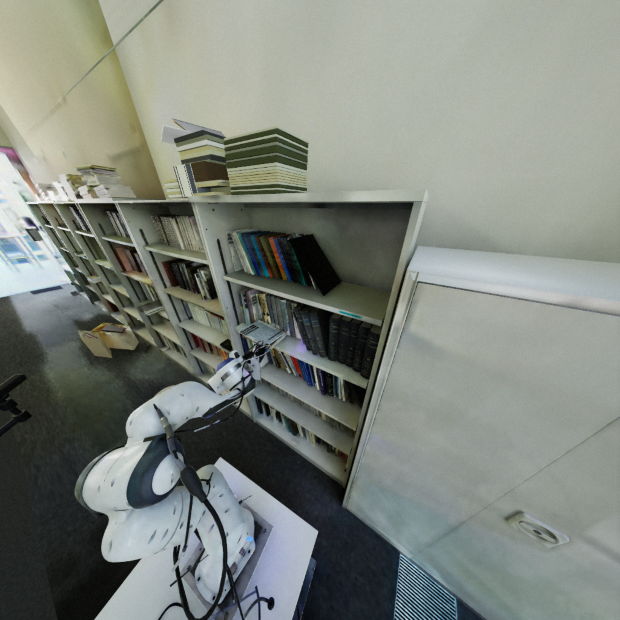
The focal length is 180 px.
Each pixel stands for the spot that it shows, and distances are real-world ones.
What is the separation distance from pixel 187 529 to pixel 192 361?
7.001 feet

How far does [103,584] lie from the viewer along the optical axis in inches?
42.24

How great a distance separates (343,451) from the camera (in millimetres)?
1259

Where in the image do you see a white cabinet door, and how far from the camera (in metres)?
(498,374), 0.449 metres

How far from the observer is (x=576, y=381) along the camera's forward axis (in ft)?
1.247

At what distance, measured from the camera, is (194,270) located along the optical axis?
1.541 metres

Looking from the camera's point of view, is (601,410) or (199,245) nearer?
(601,410)

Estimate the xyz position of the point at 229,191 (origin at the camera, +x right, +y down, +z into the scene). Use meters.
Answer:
(-0.351, -0.517, 0.782)

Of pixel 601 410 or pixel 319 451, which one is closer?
pixel 601 410

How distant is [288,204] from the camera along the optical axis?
954 millimetres

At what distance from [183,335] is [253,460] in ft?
4.727

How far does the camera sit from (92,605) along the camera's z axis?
1.018 meters

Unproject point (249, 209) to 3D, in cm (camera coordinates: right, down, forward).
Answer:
(-38.5, -64.4, 115.0)

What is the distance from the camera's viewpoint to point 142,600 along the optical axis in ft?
2.074

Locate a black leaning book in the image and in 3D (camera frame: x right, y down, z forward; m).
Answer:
(327, 281), at (0.092, -0.145, 0.925)

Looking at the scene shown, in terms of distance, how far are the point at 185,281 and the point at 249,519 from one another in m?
1.680

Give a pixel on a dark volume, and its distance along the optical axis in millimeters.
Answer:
[349, 358], 952 millimeters

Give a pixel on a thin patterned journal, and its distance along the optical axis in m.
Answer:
(264, 332), 1.148 m

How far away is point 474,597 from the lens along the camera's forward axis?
93.5 centimetres

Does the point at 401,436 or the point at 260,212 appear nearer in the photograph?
the point at 401,436

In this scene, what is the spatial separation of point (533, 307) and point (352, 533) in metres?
1.785
